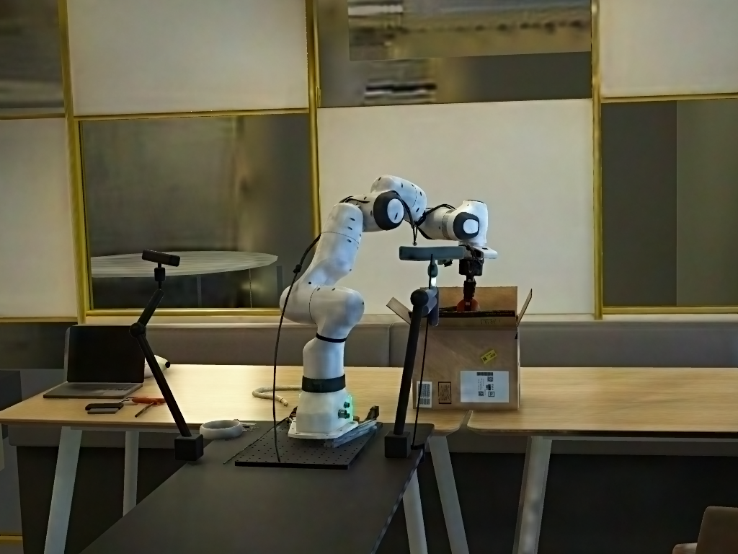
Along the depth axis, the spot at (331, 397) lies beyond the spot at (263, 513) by 0.54 meters.
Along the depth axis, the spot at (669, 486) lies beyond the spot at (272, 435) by 1.17 meters.
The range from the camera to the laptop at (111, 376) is 4.26 meters.
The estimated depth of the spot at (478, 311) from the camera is 3.60 meters.
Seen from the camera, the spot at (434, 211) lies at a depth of 3.73 meters.
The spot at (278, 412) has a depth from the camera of 3.78 meters.
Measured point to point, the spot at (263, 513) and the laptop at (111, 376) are 1.72 meters apart.
